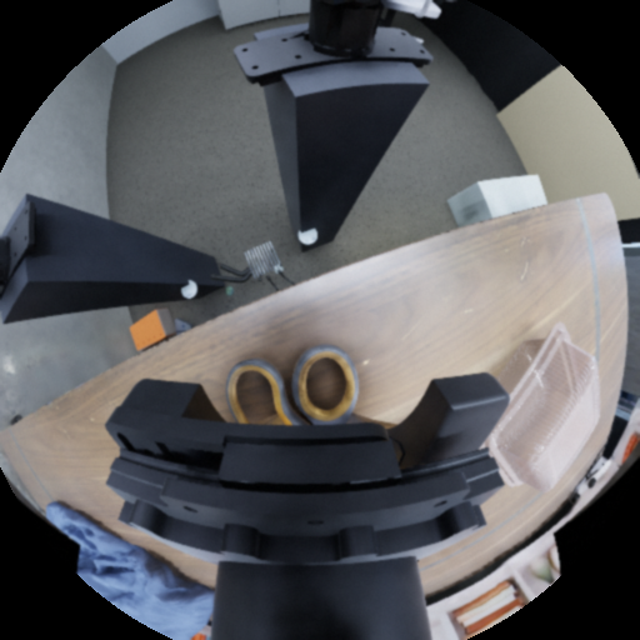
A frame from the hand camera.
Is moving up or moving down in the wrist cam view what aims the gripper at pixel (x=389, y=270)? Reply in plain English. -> Per the wrist feed, pointing the jaws at pixel (x=389, y=270) needs a move up.
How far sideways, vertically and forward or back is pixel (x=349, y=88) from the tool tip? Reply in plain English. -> Measured from the fingertips in the gripper frame, pixel (x=349, y=88) lies 3.4 centimeters right, 24.4 centimeters up and 11.0 centimeters forward.
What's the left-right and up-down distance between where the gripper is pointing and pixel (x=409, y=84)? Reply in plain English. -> To point right at pixel (x=409, y=84), I need to shift 9.5 centimeters right and 26.5 centimeters up.
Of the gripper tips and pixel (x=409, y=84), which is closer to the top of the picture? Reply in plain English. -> Pixel (x=409, y=84) is closer to the top edge than the gripper tips.
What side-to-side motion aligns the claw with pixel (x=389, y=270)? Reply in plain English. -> The lateral shift required before the jaws line up with pixel (x=389, y=270) is 5.3 centimeters right.
